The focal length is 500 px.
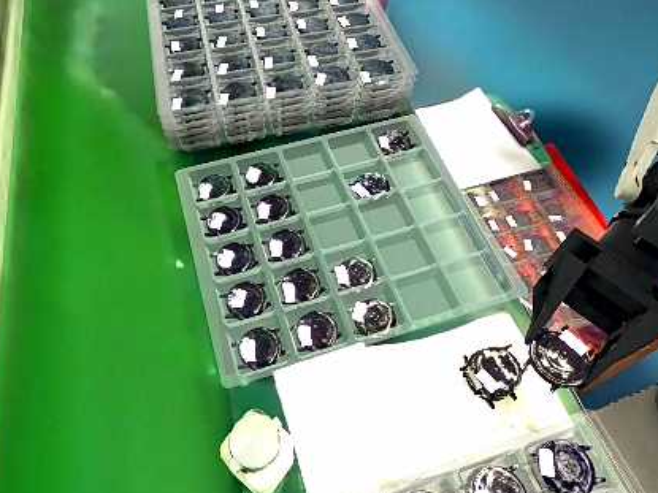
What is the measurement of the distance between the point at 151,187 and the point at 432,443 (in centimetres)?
44.1

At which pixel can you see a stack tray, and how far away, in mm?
(338, 114), 675 mm

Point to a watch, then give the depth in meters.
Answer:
[322,328], 0.541 meters

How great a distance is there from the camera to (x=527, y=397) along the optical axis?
53.1cm

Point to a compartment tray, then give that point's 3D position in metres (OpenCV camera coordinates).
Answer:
(441, 227), at (0.133, -0.026, 0.622)

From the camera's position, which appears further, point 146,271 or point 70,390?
point 146,271

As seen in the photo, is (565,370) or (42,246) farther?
(42,246)

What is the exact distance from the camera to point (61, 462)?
0.476m

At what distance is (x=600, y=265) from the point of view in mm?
439

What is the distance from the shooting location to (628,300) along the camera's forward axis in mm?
432

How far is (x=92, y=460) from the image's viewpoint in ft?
1.572

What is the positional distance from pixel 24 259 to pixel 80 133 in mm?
204

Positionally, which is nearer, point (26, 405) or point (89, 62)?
point (26, 405)

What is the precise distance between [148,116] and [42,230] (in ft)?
0.726

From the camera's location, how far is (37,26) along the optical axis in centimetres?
80.2

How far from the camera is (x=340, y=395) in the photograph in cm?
51.9

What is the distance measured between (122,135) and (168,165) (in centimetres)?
9.3

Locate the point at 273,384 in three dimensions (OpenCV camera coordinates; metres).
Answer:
(-0.058, 0.137, 0.522)

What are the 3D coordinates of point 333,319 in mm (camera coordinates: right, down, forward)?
(3, 76, 551)

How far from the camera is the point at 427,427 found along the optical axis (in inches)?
20.08
